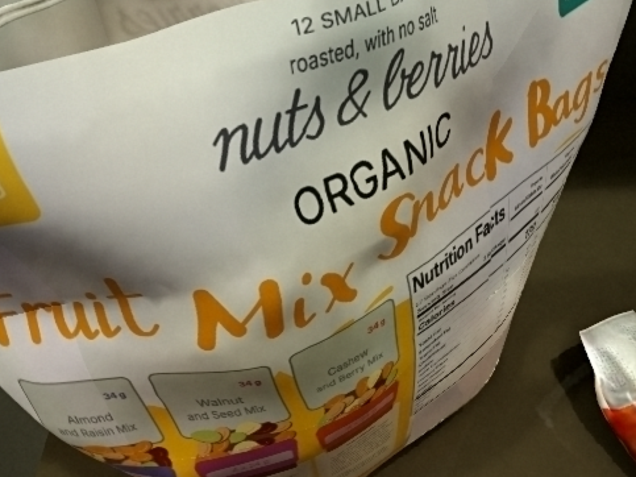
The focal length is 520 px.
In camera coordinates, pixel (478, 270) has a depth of 18.8 centimetres.
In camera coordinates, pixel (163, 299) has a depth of 13.8 centimetres.
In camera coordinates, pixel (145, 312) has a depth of 14.2 centimetres.
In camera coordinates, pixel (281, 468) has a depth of 19.2 centimetres.
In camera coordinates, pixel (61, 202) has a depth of 11.4 centimetres.
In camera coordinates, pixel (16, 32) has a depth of 15.2 centimetres.
